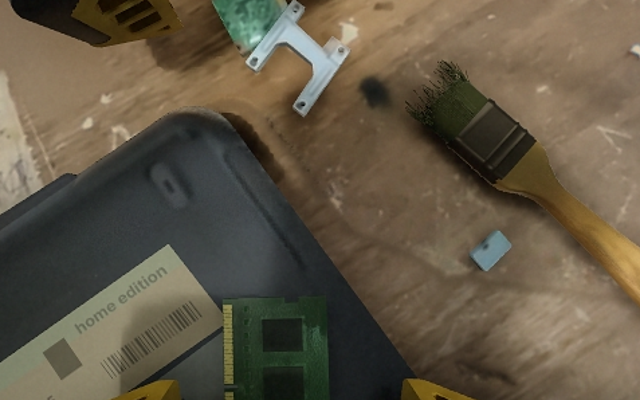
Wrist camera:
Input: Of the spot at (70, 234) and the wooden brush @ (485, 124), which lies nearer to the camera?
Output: the spot at (70, 234)
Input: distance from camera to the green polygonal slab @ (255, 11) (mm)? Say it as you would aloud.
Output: one hundred thirty-two millimetres
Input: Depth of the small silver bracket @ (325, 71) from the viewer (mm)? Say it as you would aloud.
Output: one hundred thirty-two millimetres
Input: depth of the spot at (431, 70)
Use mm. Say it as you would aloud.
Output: one hundred thirty-nine millimetres
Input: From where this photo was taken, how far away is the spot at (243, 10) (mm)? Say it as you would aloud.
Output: one hundred thirty-two millimetres
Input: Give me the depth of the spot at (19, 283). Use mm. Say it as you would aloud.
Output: ninety-two millimetres
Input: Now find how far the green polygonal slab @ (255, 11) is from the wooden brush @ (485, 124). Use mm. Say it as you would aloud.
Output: ninety-seven millimetres
